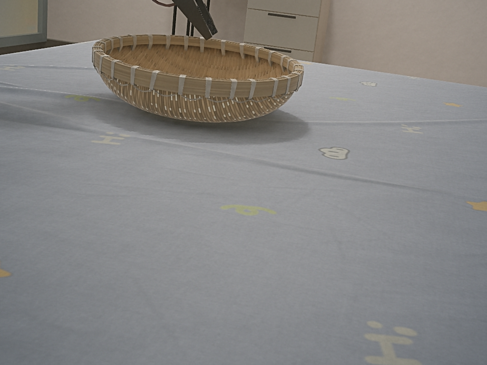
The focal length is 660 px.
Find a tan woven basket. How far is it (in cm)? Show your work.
Position in the image: (147, 82)
Edges: (94, 68), (298, 89)
Apparent size = √((298 - 94)² + (89 - 68)²) = 205 px
Physical size ≈ 25.5 cm
Depth = focal length · physical size / apparent size = 660 · 25.5 / 205 = 82.1 cm
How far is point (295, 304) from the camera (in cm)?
40.1
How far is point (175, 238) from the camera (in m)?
0.475
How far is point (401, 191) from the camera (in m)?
0.647
